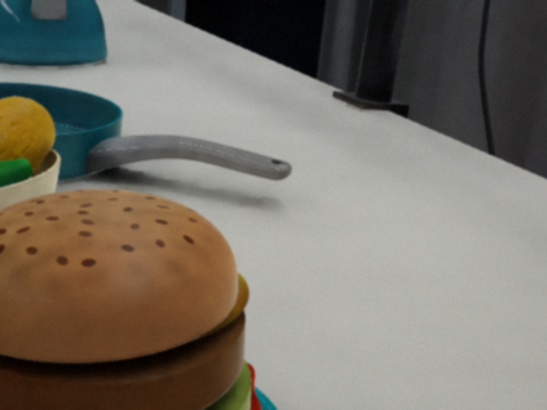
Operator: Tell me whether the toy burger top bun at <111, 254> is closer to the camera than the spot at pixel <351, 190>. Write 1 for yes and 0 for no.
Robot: 1
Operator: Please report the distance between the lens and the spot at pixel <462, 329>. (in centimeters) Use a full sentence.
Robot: In camera coordinates, the spot at pixel <462, 329> has a depth of 30 centimetres.
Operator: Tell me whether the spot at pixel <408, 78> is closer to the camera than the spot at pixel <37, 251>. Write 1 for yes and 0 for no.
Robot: 0
